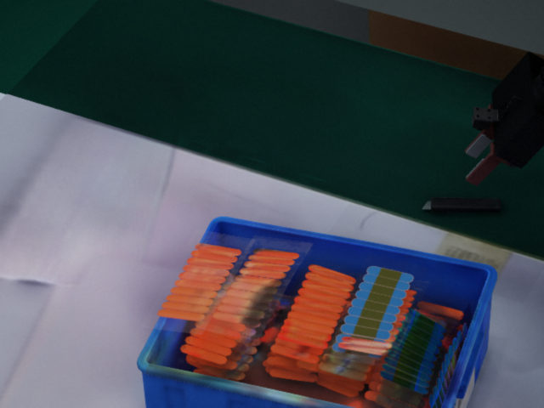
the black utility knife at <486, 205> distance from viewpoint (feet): 8.9
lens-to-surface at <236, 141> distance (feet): 9.4
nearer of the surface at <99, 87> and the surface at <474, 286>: surface at <474, 286>
